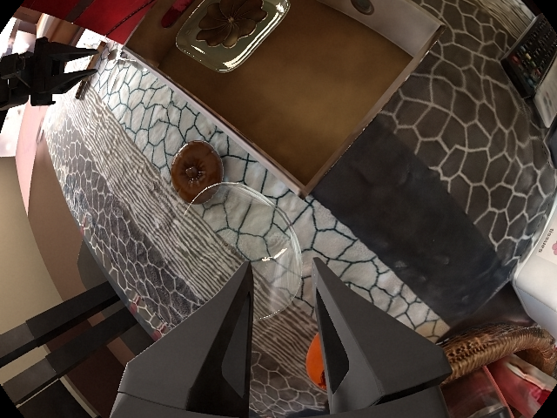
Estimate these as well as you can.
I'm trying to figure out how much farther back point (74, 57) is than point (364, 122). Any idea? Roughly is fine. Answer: approximately 6 cm
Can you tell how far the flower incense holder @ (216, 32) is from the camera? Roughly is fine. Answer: approximately 18 cm
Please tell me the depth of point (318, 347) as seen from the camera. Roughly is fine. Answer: approximately 18 cm
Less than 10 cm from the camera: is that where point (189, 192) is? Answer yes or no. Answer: no
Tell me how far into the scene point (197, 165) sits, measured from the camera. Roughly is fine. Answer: approximately 22 cm
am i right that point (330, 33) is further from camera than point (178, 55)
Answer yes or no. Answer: no
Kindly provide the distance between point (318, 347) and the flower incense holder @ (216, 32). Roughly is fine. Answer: approximately 33 cm
